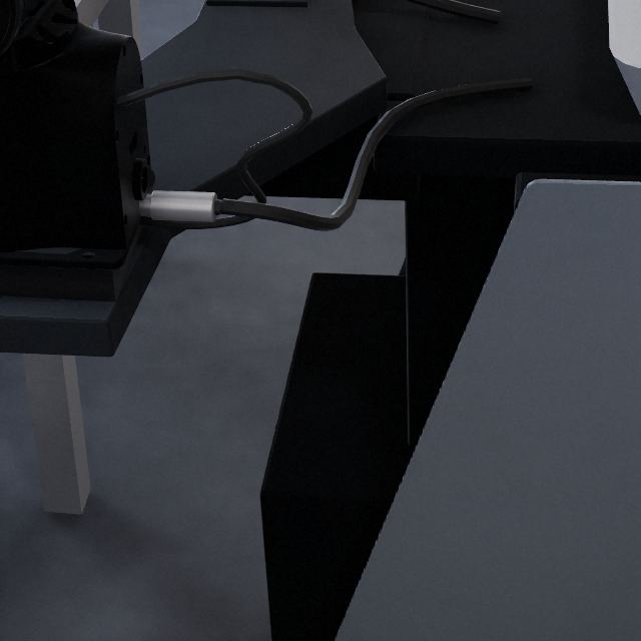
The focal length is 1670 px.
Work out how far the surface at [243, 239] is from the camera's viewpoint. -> About 2.19 metres.
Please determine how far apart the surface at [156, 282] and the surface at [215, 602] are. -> About 0.57 metres.
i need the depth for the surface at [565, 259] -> About 0.85 metres.
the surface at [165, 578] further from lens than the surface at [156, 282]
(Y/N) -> N.
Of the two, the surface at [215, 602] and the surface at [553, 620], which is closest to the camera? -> The surface at [553, 620].
